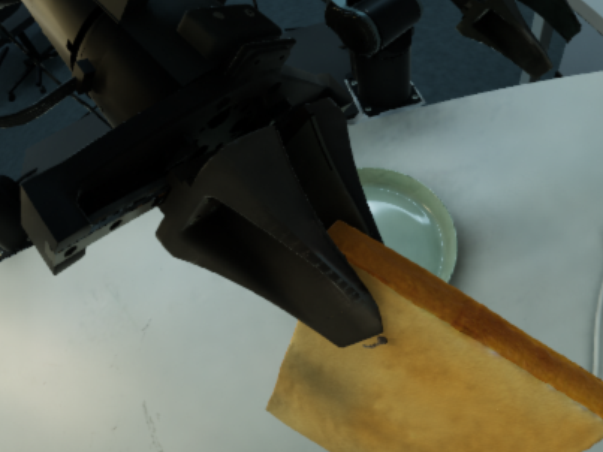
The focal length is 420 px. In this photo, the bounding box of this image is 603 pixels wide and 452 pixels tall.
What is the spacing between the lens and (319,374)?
155mm

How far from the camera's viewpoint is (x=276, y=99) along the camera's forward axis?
5.84 inches

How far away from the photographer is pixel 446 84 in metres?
1.584

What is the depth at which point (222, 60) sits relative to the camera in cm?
11.5

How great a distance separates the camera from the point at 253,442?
34.8 centimetres

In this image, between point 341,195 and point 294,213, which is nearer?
point 294,213

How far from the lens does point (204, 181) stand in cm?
10.8

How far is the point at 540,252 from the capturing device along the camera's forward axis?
15.33 inches

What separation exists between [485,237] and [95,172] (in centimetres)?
39.9

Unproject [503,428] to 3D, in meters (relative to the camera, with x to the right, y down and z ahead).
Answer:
(0.066, 0.064, 0.113)

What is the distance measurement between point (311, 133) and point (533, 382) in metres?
0.102

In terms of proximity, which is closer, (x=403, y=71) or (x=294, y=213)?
(x=294, y=213)

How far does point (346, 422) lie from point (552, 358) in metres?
0.090

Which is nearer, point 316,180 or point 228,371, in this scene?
point 316,180

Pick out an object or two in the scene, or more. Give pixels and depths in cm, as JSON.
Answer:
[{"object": "toast", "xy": [439, 368], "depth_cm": 11.9}]

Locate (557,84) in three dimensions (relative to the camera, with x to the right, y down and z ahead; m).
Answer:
(0.366, -0.215, 0.509)

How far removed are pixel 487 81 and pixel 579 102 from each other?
121.7cm

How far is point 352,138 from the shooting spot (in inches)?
20.17
